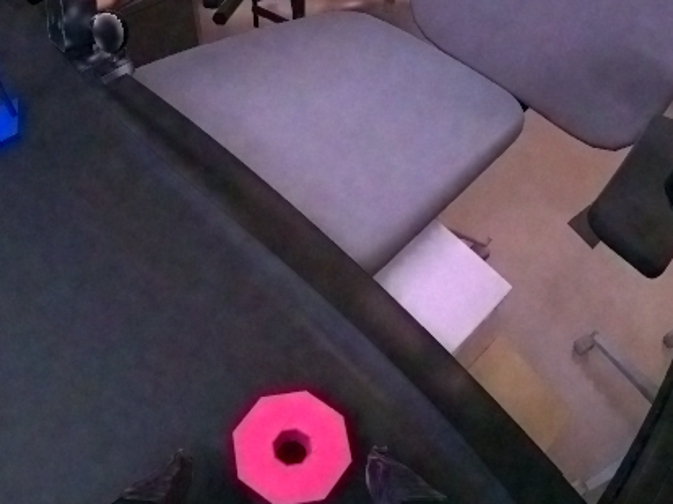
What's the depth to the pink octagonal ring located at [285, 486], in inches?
Estimated at 4.8 in.
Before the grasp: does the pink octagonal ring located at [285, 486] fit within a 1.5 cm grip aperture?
no
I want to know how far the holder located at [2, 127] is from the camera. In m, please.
0.225 m, roughly.
